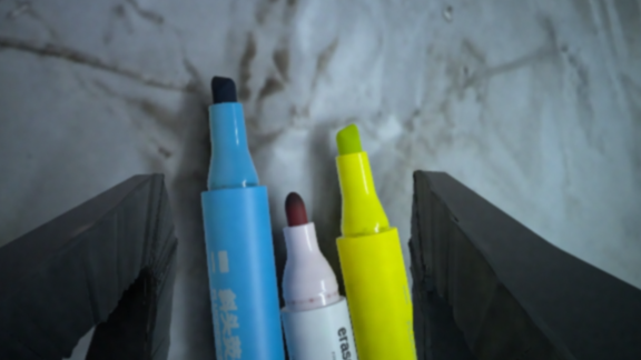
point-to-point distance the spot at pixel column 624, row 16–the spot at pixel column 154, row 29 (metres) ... 0.137
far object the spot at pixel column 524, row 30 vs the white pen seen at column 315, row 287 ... spot at pixel column 524, row 30
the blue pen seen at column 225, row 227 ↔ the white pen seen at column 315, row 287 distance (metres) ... 0.024
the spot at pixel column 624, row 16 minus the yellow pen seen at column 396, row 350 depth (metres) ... 0.045
